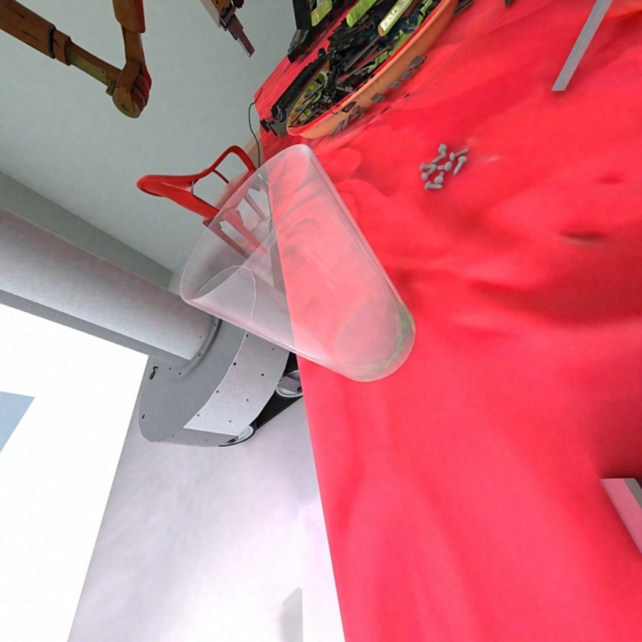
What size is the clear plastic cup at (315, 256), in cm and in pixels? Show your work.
Physical size ≈ 7.4 cm
Edge pixels: (219, 211), (399, 295)
Size in pixels = √((399 - 219)² + (295 - 211)²) = 199 px
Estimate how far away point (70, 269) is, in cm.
45.6
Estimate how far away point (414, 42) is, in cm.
21.2
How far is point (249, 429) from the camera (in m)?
0.81
